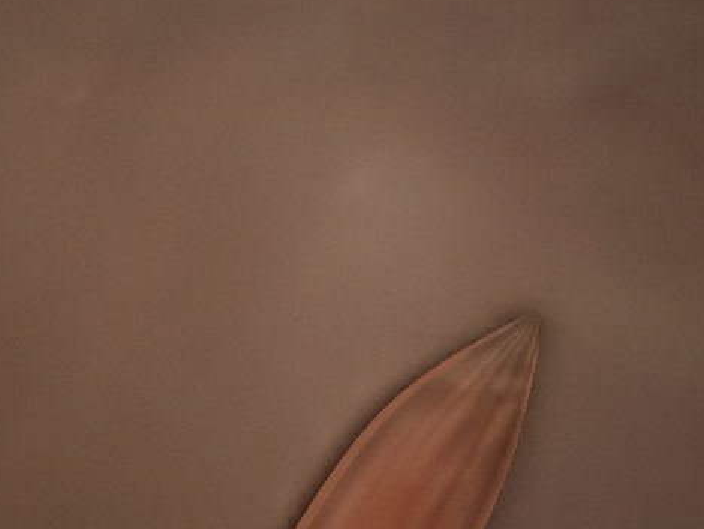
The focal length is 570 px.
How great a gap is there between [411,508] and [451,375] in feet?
0.136

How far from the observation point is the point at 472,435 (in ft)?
0.591

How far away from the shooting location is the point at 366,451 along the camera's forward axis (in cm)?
18.8

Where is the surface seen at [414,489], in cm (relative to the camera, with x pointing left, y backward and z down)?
(-1.9, -18.1, 7.0)

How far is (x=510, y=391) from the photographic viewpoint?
0.181m

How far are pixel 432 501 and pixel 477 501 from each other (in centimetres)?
1.4

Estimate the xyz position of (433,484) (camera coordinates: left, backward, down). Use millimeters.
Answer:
(-25, -179, 68)

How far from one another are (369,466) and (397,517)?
0.017 metres

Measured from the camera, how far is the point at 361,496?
0.184 meters

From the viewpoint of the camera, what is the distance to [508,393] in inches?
7.11

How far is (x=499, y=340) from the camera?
0.187 meters

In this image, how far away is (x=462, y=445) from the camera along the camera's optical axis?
18.0 centimetres

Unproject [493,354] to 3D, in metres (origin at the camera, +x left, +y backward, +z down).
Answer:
(-0.046, -0.186, 0.030)

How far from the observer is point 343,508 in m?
0.185

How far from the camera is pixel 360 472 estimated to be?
0.611 feet

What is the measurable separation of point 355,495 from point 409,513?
1.8 centimetres

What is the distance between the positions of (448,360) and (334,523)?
0.200 ft
